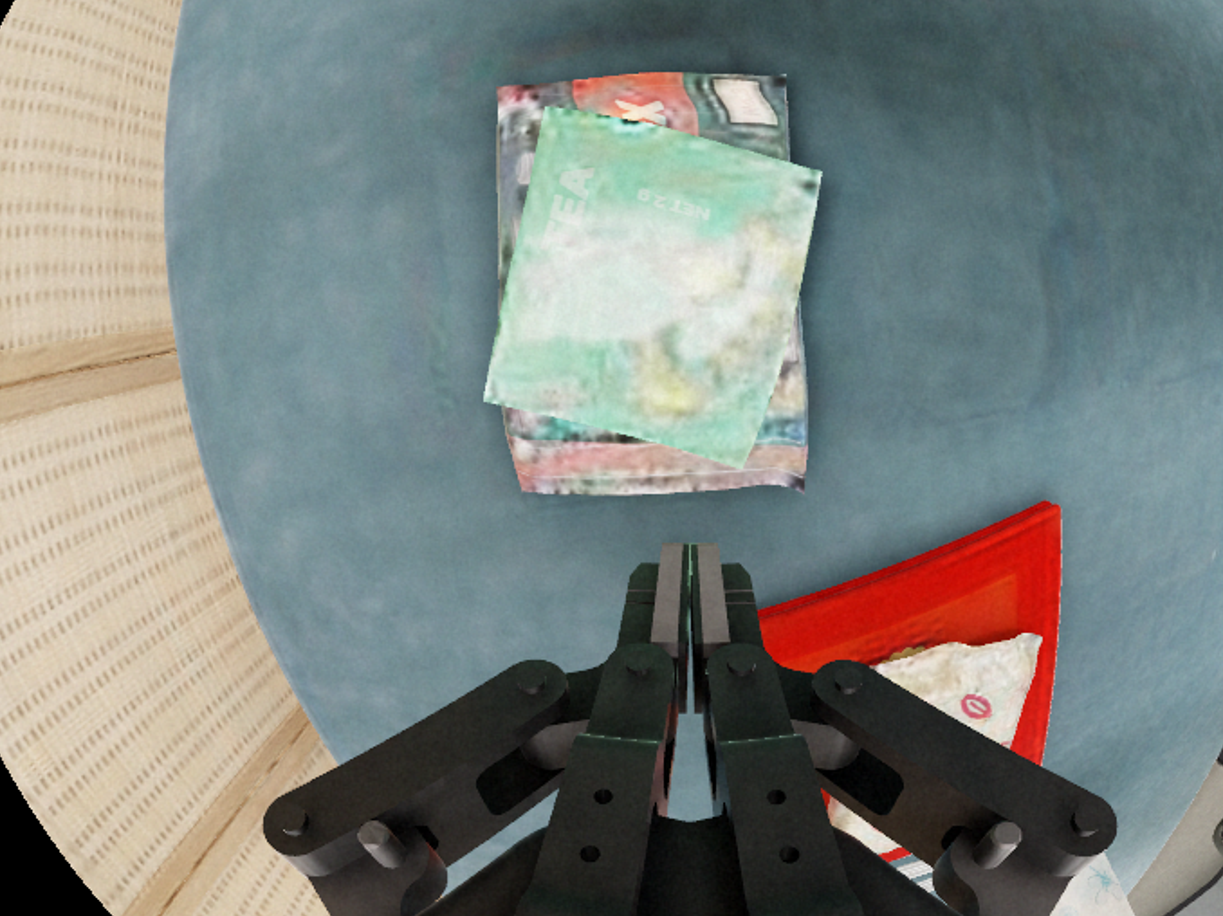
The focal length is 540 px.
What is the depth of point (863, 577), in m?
0.196
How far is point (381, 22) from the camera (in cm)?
16.0
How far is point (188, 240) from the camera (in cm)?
17.2
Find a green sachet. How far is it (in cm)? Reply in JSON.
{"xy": [630, 215], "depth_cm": 15.6}
